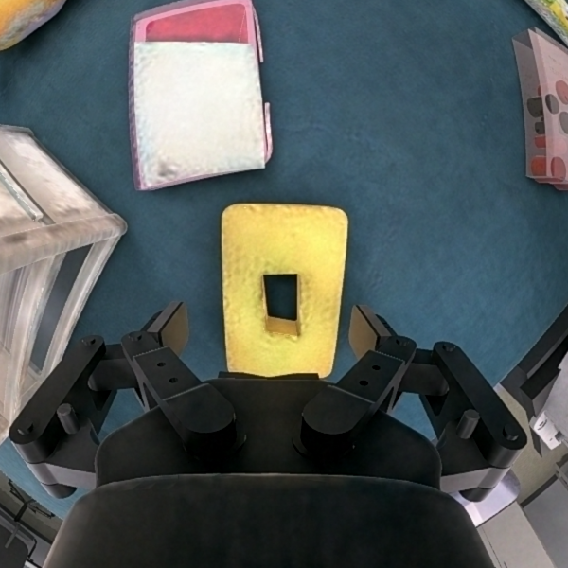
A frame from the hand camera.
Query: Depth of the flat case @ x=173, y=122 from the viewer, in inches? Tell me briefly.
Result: Estimated at 5.4in.
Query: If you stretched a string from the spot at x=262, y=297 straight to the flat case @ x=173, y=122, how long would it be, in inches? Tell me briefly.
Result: They're about 4.5in apart.
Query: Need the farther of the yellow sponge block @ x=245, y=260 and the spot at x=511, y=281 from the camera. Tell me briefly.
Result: Farther: the spot at x=511, y=281
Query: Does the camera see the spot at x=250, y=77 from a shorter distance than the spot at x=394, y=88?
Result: yes
